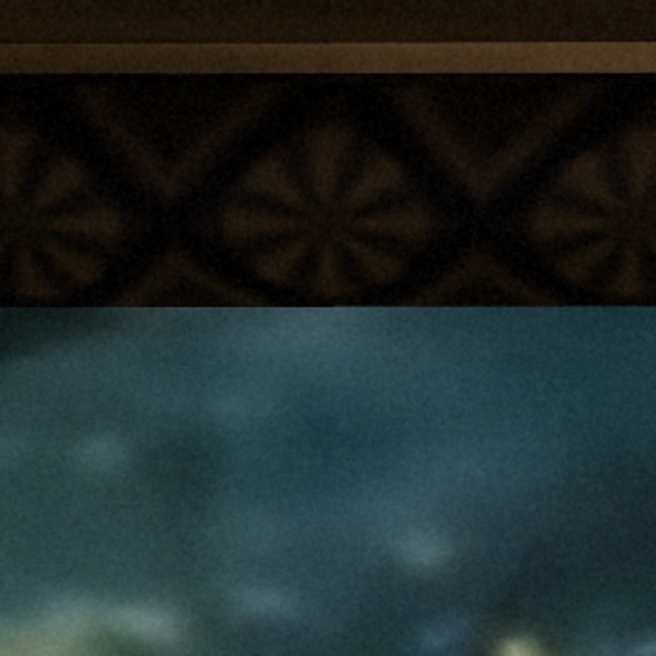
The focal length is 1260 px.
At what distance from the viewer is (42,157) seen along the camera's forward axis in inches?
3.28

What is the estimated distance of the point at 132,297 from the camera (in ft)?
0.298

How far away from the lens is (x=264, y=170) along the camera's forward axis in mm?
83

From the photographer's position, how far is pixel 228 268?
8.8cm

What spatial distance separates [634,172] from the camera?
8.1 cm

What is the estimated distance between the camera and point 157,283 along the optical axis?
0.293ft

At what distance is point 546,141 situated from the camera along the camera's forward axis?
81 mm

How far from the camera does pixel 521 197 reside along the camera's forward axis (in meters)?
0.083
